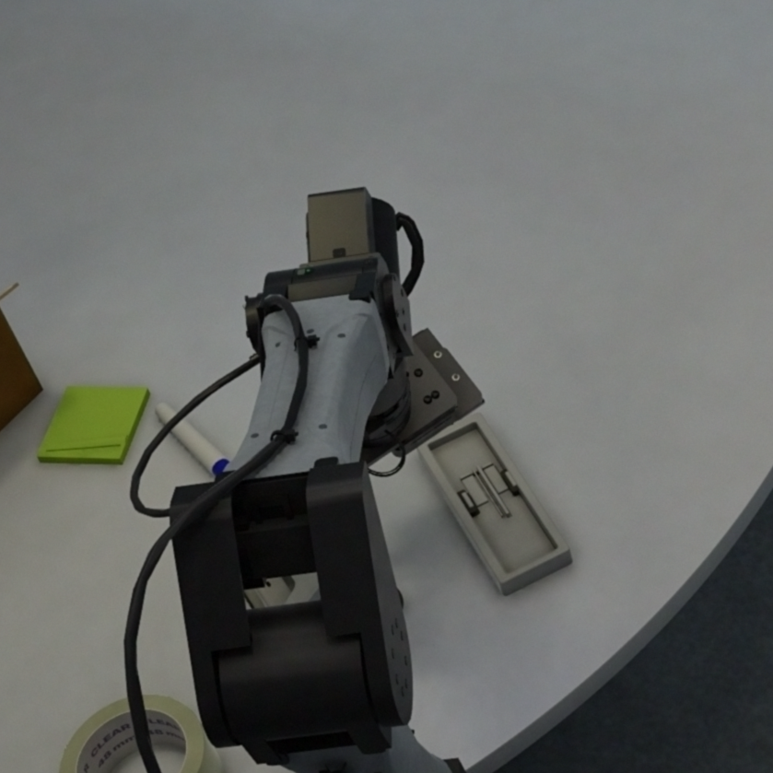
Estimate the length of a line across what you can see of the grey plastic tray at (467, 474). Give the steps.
Physical span ≈ 6.0 cm
Edge pixels: (460, 525), (527, 484)
Span in the image = √((527 - 460)² + (525 - 484)²) = 79 px
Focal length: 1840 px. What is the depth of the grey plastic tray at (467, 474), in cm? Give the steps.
Distance from the camera = focal length · physical span / span in the image = 1840 · 6.0 / 79 = 139.7 cm
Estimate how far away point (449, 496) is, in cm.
139.1
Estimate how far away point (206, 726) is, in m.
0.841
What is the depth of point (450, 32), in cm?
182.6
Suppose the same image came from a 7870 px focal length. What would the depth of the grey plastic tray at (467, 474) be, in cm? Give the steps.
Distance from the camera = focal length · physical span / span in the image = 7870 · 6.0 / 79 = 597.7 cm
